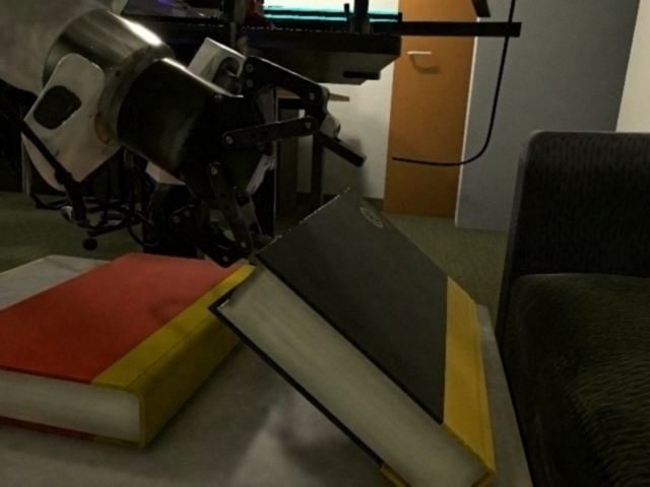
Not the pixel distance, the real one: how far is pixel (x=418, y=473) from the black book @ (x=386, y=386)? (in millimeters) About 51 mm apart.
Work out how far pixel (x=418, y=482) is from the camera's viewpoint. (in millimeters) It's 262 mm away.
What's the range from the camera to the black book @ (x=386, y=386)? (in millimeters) 253 mm.
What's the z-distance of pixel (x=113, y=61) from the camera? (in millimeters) Depth: 339 mm.
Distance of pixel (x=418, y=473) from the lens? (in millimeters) Somewhere near 261 mm.
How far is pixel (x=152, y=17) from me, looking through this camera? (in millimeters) 633 mm, roughly.
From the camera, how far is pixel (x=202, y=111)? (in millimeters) Roughly 352 mm.
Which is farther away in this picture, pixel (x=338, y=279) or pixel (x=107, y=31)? Pixel (x=107, y=31) is the farther one.
